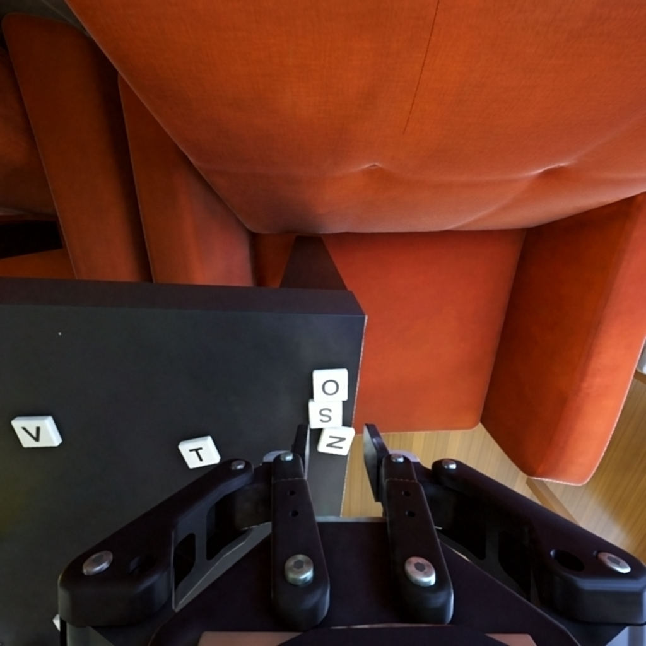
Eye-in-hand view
Question: Let me know the depth of point 270,264.
Answer: ~23 in

Question: Which one is closer up, point 163,191 or point 154,353?
Answer: point 154,353

Question: Judging from the image, how far is point 23,629 from point 154,353?
Answer: ~12 in

